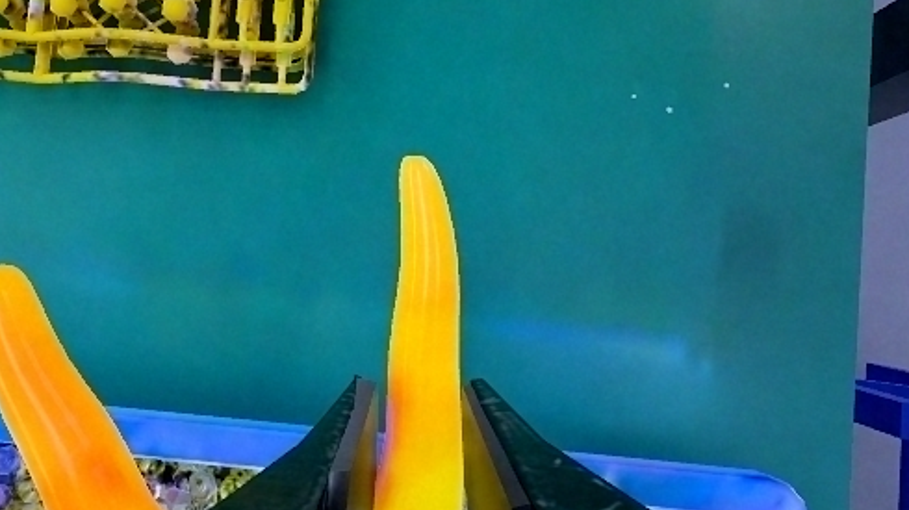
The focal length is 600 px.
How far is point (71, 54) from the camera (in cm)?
21.5
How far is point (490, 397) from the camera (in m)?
0.110
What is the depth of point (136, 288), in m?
0.228
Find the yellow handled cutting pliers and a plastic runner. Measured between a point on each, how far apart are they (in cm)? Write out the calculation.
Yellow handled cutting pliers: at (423, 488), depth ≈ 11.3 cm
Plastic runner: at (199, 84), depth ≈ 21.5 cm
Difference across the image ≈ 12.6 cm
Depth difference = 21.5 - 11.3 = 10.2 cm
Total distance = √(difference across the image² + depth difference²) = √(12.6² + 10.2²) = 16.2 cm
